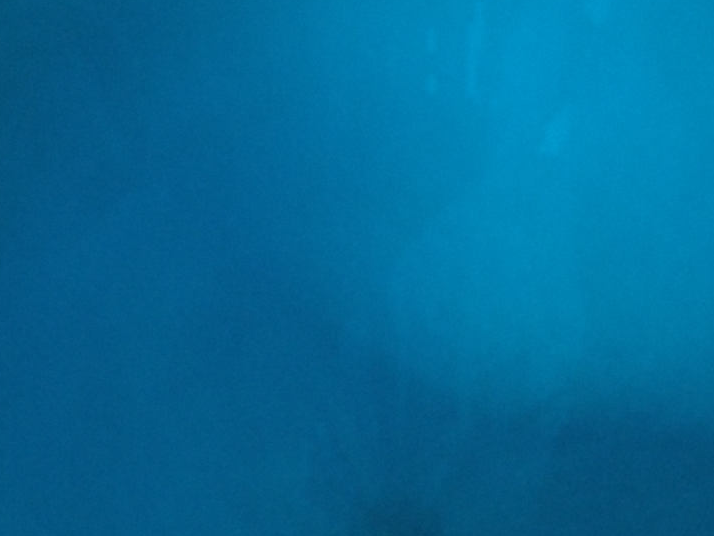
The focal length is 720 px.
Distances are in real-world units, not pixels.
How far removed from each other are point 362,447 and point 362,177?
5.4 centimetres

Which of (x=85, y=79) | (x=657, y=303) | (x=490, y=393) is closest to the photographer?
(x=85, y=79)

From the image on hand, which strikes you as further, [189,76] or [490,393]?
[490,393]

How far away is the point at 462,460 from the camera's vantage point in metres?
0.128

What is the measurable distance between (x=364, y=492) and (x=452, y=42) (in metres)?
0.084

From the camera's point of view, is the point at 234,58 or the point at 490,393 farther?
the point at 490,393

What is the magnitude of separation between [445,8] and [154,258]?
0.044m

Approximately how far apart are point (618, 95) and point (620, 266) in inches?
1.00

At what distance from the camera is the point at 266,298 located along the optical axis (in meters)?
0.109

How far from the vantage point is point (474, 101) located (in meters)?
0.089

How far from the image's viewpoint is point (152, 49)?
0.233 ft

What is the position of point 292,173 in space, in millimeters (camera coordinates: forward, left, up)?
(95, 8, 12)

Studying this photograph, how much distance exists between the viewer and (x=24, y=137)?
0.063 m

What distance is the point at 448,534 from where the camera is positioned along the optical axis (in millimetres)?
130

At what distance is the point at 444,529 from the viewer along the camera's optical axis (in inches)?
5.15

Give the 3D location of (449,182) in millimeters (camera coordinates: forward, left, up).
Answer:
(101, -13, 12)

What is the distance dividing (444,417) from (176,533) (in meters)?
0.051

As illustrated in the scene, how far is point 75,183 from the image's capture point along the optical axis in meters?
0.071

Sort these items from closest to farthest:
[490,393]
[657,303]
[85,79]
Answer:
[85,79], [657,303], [490,393]

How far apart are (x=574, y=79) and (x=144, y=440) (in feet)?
0.227

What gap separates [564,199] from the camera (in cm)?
9.5

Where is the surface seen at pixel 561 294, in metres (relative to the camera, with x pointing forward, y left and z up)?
(0.106, -0.030, -0.004)

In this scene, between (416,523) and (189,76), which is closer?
(189,76)
